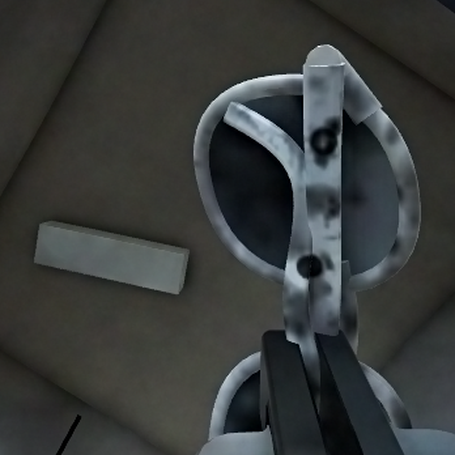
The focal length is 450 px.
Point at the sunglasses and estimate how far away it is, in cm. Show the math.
Location: (271, 161)
Edges: (246, 266), (415, 170)
Span in pixels = √((415 − 246)² + (266 − 170)²) = 194 px
True span ≈ 4.4 cm
Distance = focal length × true span ÷ span in pixels = 450 × 4.4 ÷ 194 = 10.2 cm
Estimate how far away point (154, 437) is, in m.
0.316
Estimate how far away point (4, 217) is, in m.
0.298
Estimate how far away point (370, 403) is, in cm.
7.1
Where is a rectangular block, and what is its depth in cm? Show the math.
Location: (54, 251)
Edges: (36, 240), (185, 272)
Span in pixels = √((185 − 36)² + (272 − 240)²) = 152 px
True span ≈ 9.7 cm
Distance = focal length × true span ÷ span in pixels = 450 × 9.7 ÷ 152 = 28.7 cm
